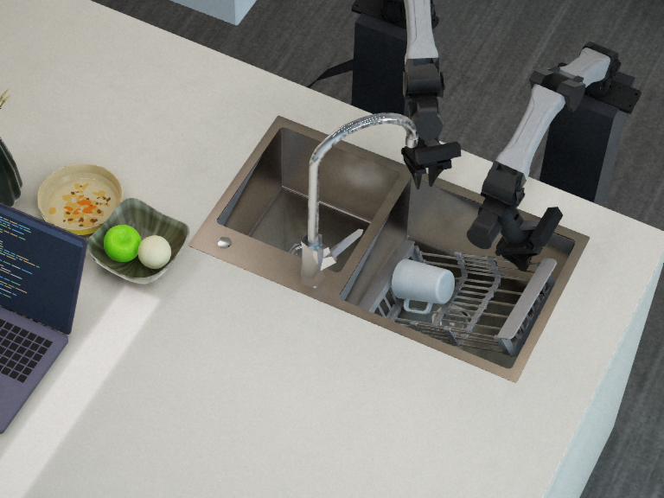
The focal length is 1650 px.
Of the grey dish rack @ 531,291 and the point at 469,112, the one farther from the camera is the point at 469,112.
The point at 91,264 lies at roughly 3.4 m from the camera.
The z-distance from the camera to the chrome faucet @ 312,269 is 3.4 m.
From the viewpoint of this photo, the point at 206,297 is 3.4 m away.
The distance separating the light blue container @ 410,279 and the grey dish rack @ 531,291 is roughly 0.3 m.
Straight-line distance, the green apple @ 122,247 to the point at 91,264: 0.1 m.
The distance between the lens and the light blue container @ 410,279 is 3.6 m.
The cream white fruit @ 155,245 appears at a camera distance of 3.4 m.
